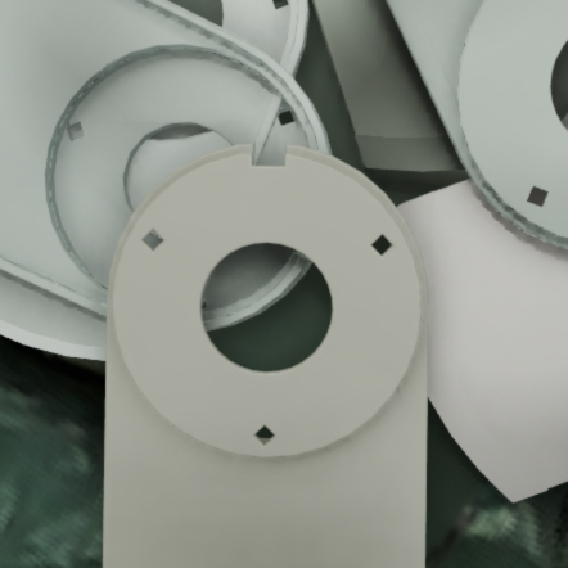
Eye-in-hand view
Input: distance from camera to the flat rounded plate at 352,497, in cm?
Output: The depth is 16.3 centimeters.
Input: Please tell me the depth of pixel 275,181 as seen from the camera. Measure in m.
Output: Roughly 0.153 meters.
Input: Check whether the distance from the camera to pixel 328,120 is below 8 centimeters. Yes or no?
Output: No
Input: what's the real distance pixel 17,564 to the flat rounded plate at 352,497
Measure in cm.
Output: Somewhere around 6.8 centimeters.
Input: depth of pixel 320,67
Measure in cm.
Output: I'd estimate 17.8 centimeters.
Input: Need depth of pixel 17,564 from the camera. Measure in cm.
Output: Its depth is about 18.3 centimeters.
